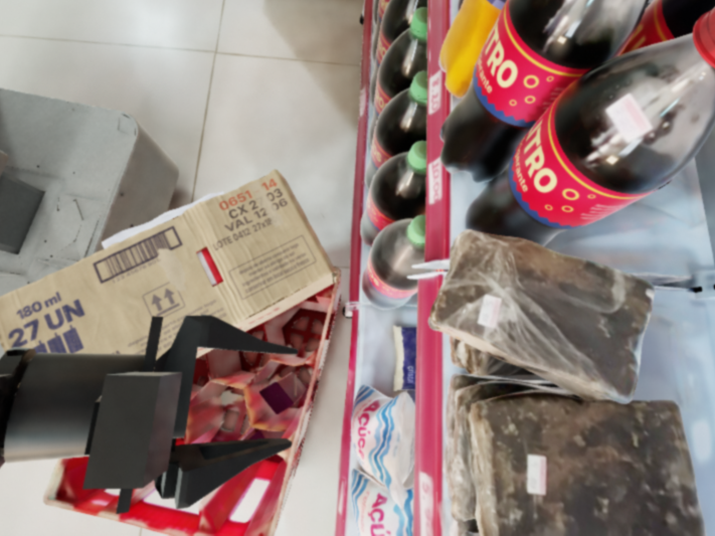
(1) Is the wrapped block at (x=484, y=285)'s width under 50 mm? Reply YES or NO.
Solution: NO
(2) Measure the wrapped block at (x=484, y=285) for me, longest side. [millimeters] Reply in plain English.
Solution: I make the wrapped block at (x=484, y=285) about 140 mm.
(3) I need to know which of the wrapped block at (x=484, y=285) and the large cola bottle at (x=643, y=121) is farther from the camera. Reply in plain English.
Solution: My answer is the wrapped block.
